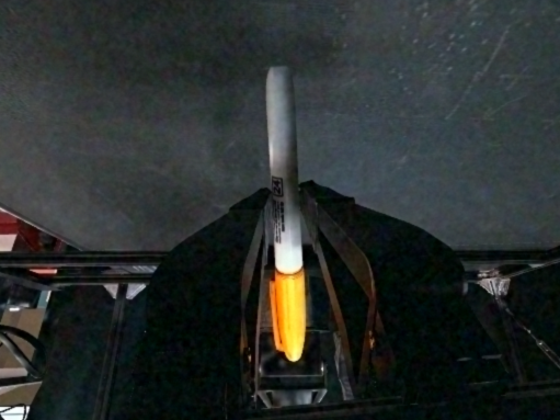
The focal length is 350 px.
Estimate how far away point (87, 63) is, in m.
0.188
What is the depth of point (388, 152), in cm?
27.8
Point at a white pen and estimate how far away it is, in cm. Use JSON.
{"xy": [287, 150], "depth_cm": 13.5}
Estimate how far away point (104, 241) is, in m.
0.489
